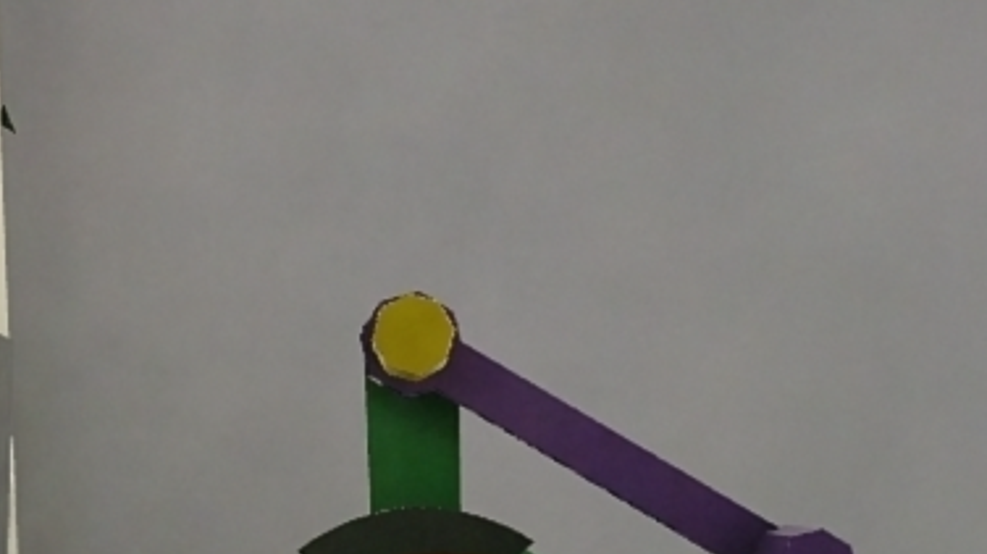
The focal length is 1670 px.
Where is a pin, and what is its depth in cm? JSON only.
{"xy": [423, 329], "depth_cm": 28.3}
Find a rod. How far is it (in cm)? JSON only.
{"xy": [518, 405], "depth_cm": 30.2}
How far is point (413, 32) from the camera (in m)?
0.59
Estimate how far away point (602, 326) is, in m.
0.60
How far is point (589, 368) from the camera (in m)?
0.60
